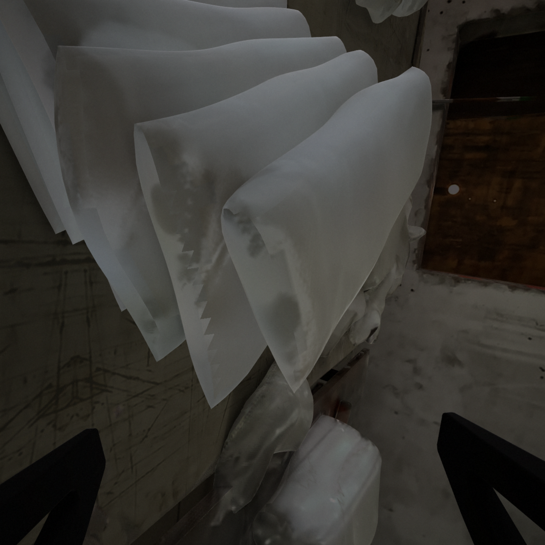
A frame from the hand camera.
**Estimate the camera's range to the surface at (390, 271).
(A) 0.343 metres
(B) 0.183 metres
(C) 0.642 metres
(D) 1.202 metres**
D

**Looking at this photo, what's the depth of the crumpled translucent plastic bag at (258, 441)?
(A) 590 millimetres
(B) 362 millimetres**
A

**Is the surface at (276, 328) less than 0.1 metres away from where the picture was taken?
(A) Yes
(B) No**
B

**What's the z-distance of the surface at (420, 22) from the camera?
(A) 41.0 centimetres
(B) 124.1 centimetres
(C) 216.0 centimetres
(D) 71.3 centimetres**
B

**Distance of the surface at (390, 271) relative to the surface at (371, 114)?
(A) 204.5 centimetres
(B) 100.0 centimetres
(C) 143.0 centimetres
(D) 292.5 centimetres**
B

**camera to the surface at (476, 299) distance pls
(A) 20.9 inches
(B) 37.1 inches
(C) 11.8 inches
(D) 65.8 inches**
D

